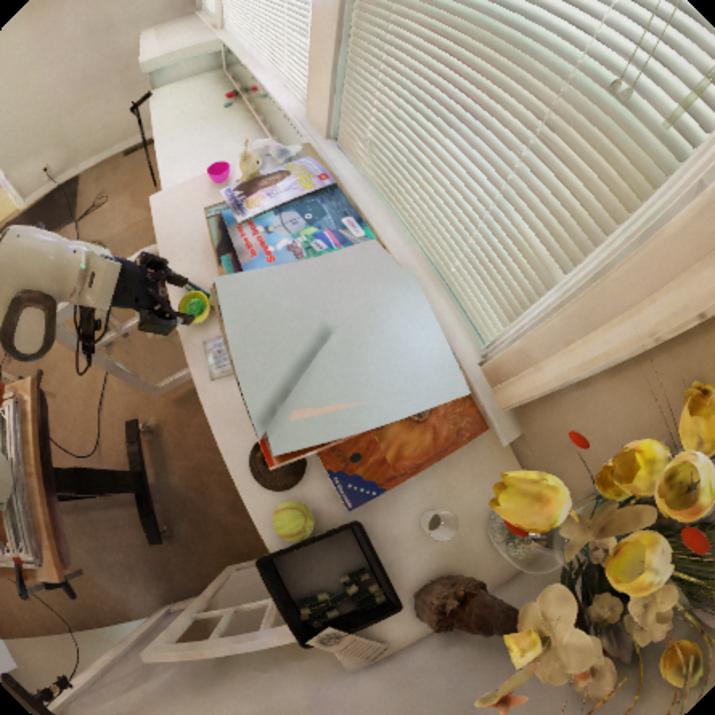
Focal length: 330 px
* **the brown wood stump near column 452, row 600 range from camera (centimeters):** 37.3
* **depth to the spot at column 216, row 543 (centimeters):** 132.1
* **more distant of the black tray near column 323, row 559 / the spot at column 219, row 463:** spot at column 219, row 463
